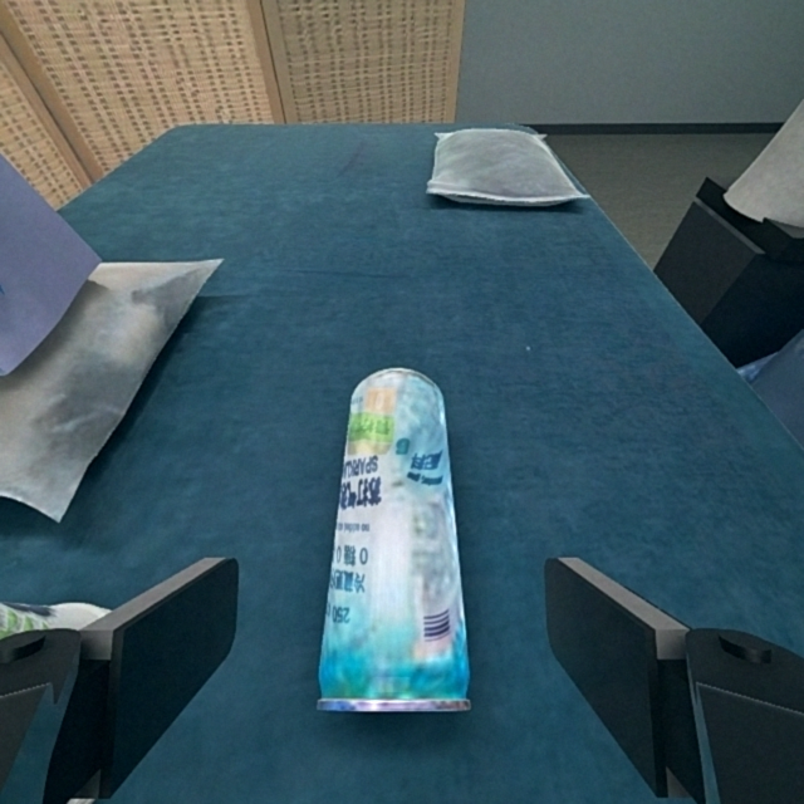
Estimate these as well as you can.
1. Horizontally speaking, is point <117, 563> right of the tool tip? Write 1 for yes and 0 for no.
0
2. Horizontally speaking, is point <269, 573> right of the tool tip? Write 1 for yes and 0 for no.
0
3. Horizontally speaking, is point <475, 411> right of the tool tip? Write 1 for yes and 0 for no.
1
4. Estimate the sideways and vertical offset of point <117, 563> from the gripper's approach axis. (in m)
0.143 meters to the left and 0.023 meters down
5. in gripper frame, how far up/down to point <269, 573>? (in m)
0.027 meters down
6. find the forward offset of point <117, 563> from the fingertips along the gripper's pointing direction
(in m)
0.096 meters
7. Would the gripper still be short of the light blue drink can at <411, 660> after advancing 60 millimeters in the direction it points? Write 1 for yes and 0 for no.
0
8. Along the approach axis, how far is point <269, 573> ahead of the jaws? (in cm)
9.3 centimeters
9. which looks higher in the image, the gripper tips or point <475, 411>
point <475, 411>
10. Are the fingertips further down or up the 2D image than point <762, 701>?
up
